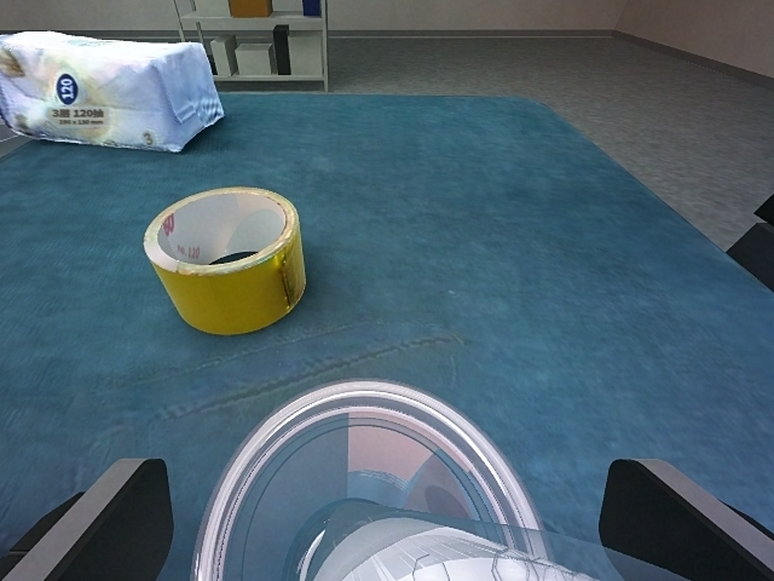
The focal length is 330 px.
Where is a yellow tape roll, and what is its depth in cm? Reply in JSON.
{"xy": [237, 225], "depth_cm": 25.0}
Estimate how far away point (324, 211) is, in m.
0.310
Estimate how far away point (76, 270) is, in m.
0.254
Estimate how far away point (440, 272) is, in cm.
25.1
